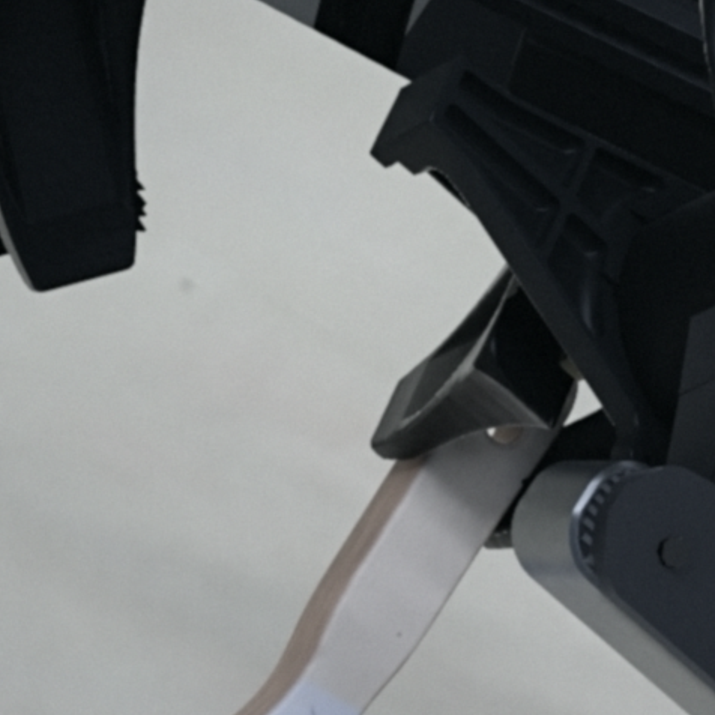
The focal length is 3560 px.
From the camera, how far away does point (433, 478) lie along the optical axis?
780mm

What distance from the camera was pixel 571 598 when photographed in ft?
2.19

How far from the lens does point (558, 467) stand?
670 millimetres

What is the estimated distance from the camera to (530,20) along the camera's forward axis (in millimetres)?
1154

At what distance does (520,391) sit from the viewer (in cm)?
72.6

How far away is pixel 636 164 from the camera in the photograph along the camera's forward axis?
73.5cm

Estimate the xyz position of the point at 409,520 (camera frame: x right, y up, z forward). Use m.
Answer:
(0.011, -0.036, 0.777)

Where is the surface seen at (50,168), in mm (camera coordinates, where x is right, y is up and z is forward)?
(-58, 36, 677)

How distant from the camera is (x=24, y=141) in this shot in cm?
67.5

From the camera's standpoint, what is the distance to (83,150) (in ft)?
2.23

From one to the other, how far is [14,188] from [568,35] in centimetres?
50.1

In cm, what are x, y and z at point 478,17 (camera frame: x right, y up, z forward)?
(6.0, 17.0, 177.9)

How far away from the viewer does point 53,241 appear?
0.68 m

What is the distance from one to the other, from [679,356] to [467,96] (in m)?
0.07
